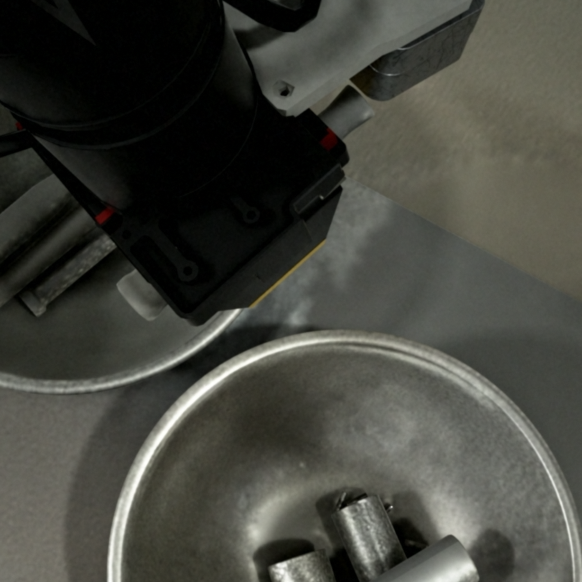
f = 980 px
Where along the depth axis is the short metal cylinder at [366, 517], counting from the camera? Give it in millimeters. Number only. -> 460
How far back from the lens is the point at [182, 295]? Give it in millimeters. Number only. -> 264
Of the point at [410, 359] and the point at [43, 59], which one is farther from the camera? -> point at [410, 359]
From the viewpoint of this shot, is the point at [159, 434] under 200 millimeters away? Write 1 for yes and 0 for no. -> 0
does the point at [99, 507] exceed 600 millimeters in distance from the camera
Write 1 for yes and 0 for no. -> 0
Is the gap between the camera and the point at [462, 380] smaller than 200 millimeters? Write 1 for yes and 0 for no. -> 0
Let me know whether the point at [498, 423] is farther from the camera than 320 millimeters. Write 1 for yes and 0 for no. -> 1
